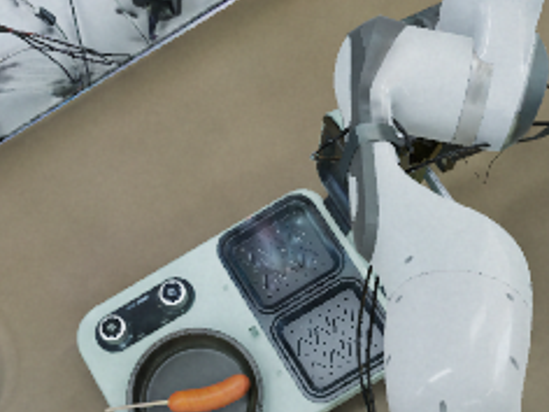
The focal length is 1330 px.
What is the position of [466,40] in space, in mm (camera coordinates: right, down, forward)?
(169, -145, 1179)

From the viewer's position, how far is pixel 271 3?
1829 millimetres

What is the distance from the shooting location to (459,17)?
47.42 inches

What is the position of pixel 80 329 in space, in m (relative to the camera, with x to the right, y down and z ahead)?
(-0.241, 0.153, 1.636)

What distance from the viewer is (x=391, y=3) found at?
5.940ft

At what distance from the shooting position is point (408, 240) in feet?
3.367

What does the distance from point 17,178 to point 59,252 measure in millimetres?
125

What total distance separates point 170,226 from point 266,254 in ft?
0.488

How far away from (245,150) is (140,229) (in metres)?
0.173

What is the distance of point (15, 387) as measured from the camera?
167.3cm

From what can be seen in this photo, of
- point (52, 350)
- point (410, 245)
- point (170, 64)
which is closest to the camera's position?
point (410, 245)

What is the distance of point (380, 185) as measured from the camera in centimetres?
106.8

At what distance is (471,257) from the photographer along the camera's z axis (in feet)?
3.270

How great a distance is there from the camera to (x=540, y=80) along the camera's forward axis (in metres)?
1.177

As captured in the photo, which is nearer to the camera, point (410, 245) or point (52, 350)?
point (410, 245)

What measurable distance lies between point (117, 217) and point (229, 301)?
21.3cm

